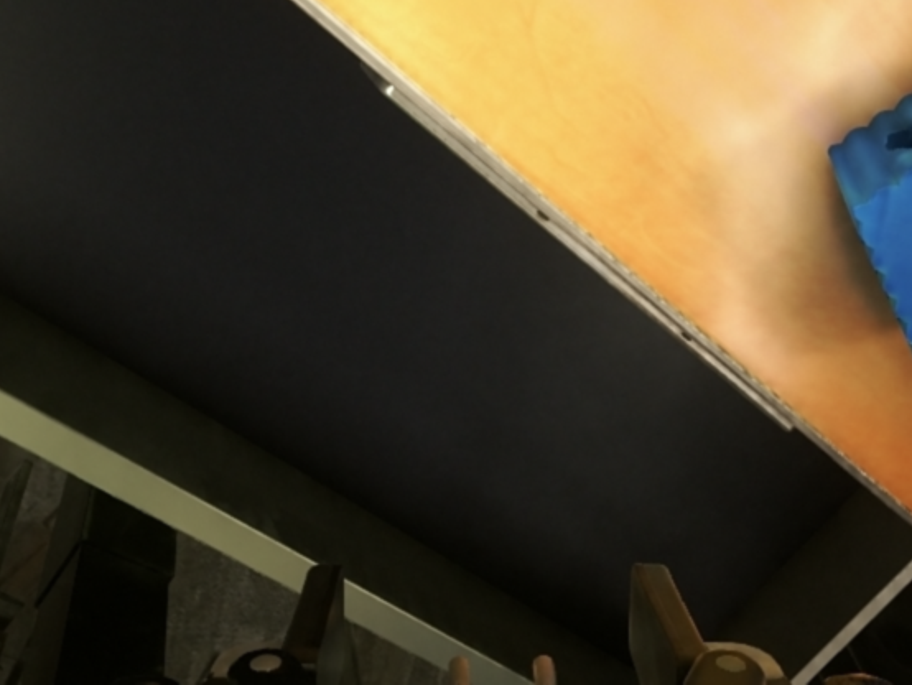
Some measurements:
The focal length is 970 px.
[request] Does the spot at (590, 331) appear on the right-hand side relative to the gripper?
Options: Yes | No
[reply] Yes
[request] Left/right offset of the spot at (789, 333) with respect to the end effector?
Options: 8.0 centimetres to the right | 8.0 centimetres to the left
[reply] 8.0 centimetres to the right
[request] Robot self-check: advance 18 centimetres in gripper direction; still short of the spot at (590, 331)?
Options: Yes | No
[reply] Yes
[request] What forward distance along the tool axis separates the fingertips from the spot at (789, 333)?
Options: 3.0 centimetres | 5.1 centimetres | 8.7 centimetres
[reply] 5.1 centimetres
